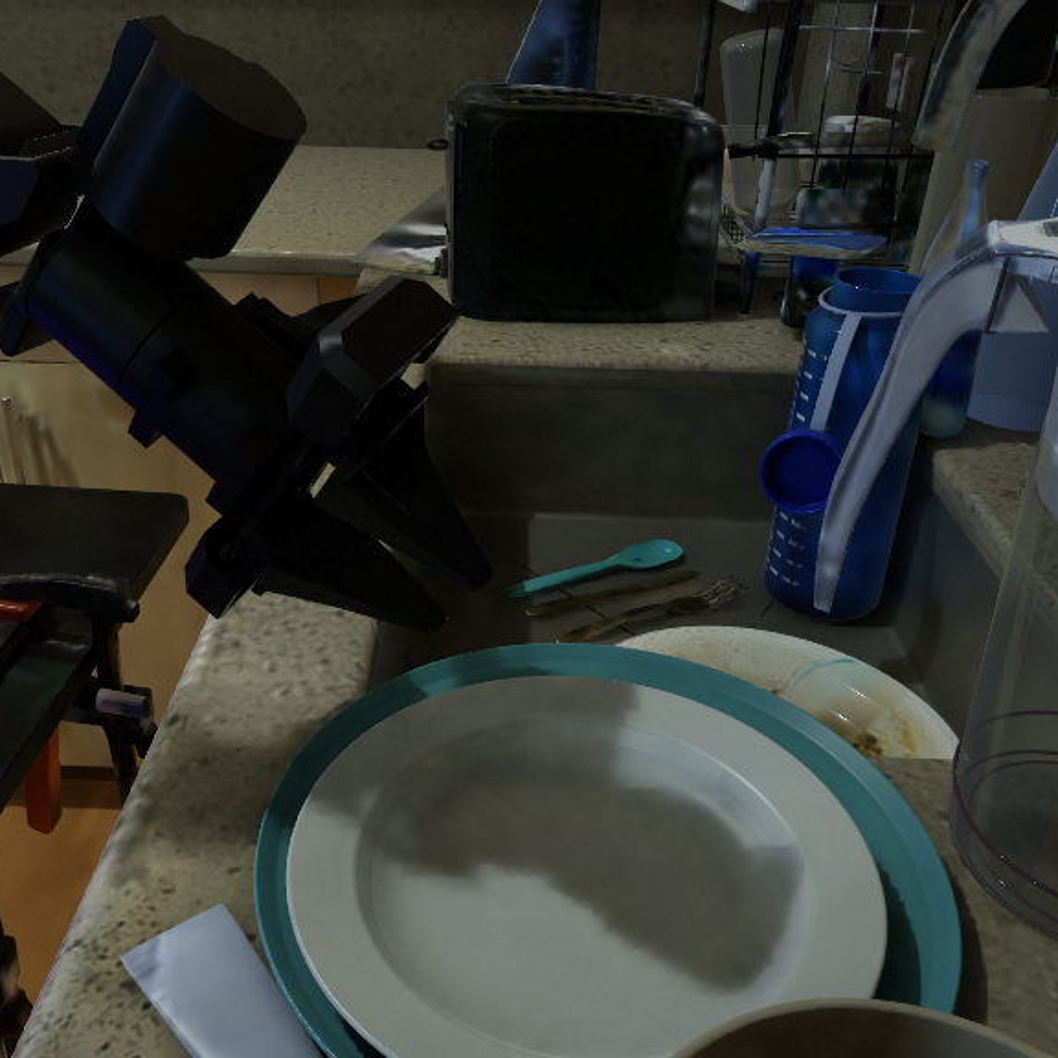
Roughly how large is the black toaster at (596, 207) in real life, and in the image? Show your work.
Physical span ≈ 25.4 cm
Opposite edges: (446, 199), (719, 215)
Apparent span = √((719 - 446)² + (215 - 199)²) = 273 px
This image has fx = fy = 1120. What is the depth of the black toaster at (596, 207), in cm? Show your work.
Distance from the camera = focal length × physical span / apparent span = 1120 × 25.4 / 273 = 104.2 cm
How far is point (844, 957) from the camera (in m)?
0.39
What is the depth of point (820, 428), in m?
0.79
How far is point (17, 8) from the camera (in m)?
1.73
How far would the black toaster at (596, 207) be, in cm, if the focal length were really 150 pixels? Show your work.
Distance from the camera = focal length × physical span / apparent span = 150 × 25.4 / 273 = 14.0 cm
